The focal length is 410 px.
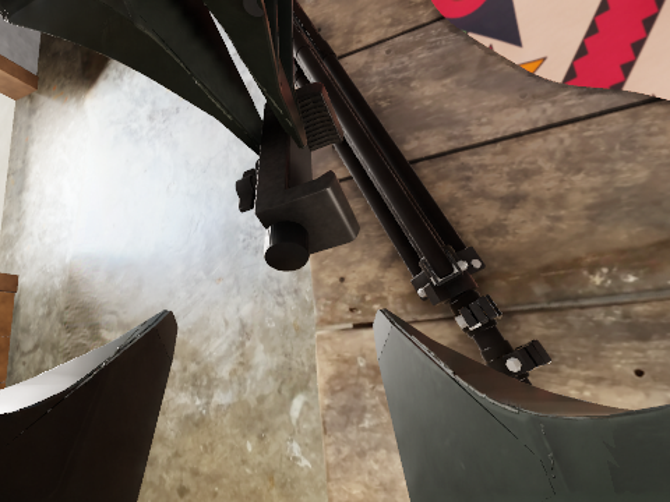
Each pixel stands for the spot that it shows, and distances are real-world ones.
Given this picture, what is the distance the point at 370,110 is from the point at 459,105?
0.265ft

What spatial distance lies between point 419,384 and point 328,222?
7.0cm

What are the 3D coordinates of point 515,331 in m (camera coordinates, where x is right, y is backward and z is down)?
(0.141, -0.340, 0.063)

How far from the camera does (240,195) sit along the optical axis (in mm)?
185

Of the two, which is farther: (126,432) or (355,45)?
(355,45)

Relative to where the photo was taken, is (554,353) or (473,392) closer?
(473,392)

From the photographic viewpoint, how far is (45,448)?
6.8 centimetres

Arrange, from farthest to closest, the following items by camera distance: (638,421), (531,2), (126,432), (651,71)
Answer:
(531,2) > (651,71) > (126,432) > (638,421)

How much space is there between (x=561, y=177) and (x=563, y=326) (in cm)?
11.9

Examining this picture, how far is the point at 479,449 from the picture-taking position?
80 millimetres

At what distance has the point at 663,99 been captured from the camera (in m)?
0.34

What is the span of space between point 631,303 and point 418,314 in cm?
15.0

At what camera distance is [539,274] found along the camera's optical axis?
34.4 centimetres

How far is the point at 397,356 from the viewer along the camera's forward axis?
126 mm

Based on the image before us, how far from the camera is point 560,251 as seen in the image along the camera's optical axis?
1.123 ft

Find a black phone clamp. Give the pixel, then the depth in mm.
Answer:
(292, 239), 147 mm

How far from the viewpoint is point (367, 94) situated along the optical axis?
426 mm

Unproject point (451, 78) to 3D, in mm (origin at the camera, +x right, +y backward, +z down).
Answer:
(107, -399, -162)

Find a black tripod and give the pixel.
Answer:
[371, 169]
